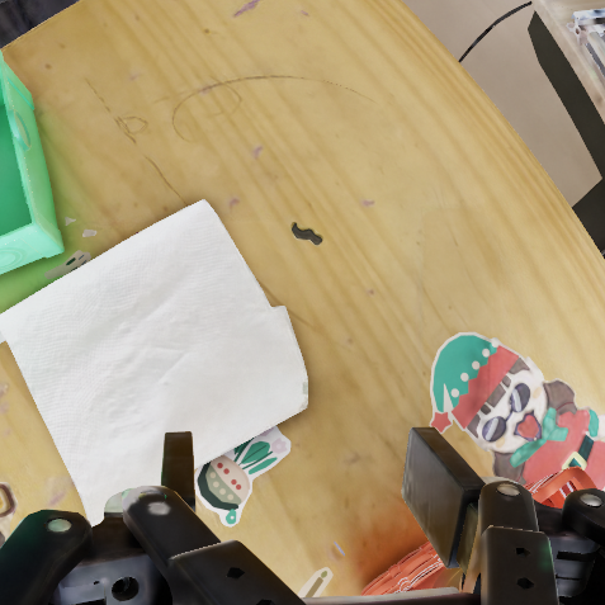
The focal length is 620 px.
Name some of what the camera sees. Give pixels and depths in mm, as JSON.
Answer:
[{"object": "white kitchen paper", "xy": [128, 348], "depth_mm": 355}]

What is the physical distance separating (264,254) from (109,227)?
0.322 feet

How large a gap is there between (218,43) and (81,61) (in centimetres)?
9.7

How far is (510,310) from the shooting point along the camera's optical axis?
37.3 centimetres

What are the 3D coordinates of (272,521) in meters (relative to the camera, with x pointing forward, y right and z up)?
(0.338, -0.015, -0.124)

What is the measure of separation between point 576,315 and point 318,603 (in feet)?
1.101

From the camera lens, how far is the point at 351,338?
0.365 m

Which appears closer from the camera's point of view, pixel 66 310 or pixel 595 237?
pixel 66 310

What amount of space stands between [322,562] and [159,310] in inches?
6.93

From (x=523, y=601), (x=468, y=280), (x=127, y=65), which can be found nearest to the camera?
(x=523, y=601)

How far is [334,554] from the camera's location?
0.335m

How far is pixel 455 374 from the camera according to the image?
362 mm

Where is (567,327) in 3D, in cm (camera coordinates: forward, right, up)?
(37.2, 16.8, -1.1)

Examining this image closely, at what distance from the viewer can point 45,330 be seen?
1.162 ft

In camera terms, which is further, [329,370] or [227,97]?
[227,97]

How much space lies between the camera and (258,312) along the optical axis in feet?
1.192

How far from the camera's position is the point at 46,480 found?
0.337 meters

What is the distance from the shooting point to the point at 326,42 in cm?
41.2
